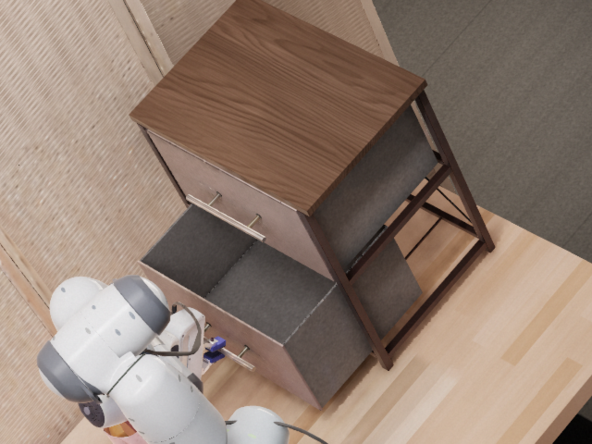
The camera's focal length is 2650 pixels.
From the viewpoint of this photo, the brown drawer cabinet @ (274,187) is 14.0 ft away.
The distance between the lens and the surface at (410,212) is 14.6 ft.
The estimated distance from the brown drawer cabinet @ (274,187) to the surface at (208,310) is 1.1 ft.
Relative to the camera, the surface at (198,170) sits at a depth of 14.6 ft.
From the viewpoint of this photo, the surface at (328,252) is 14.2 ft away.
